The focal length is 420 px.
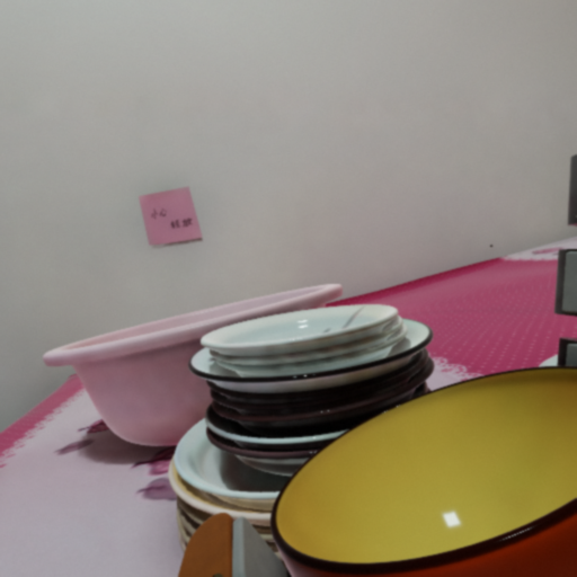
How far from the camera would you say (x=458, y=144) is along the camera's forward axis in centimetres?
131.1

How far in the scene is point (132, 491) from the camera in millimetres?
342

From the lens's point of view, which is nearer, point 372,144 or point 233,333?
point 233,333

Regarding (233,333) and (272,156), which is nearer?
(233,333)

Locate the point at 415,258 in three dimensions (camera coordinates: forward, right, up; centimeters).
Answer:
(129.0, 38.8, 9.1)

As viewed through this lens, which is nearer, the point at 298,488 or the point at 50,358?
the point at 298,488

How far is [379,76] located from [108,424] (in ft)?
4.015

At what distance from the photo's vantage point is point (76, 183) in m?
1.116

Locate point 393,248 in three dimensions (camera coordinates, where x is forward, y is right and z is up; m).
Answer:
(1.277, 0.319, 0.121)

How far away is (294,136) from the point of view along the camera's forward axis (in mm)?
1219

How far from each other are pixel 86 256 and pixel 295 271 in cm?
57.0

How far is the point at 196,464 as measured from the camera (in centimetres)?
29.0

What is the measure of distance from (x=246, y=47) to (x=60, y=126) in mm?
550

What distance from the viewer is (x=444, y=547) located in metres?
0.179

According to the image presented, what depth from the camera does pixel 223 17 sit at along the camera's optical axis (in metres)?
1.179

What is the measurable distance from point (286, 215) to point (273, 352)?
100.9 cm

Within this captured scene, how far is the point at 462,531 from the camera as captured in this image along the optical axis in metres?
0.182
